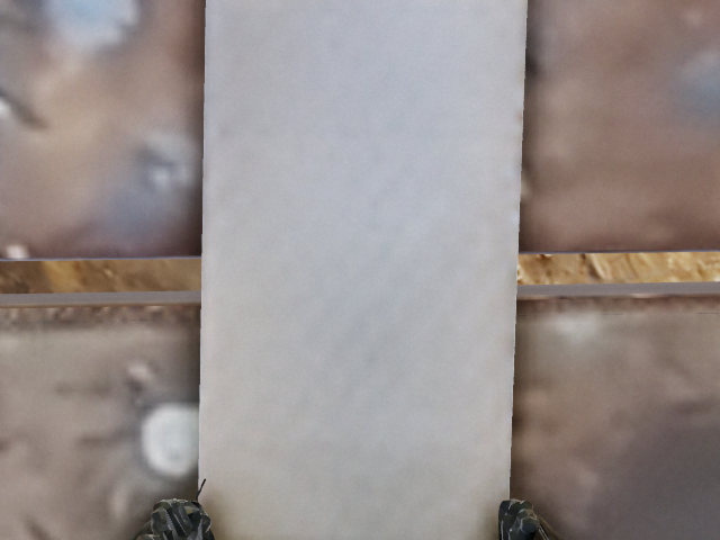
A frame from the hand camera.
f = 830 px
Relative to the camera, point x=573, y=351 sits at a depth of 0.10m.
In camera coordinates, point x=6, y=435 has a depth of 0.10m.
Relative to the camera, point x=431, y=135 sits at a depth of 0.09m.
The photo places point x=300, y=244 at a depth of 0.10m.
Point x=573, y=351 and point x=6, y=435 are 0.07m apart.
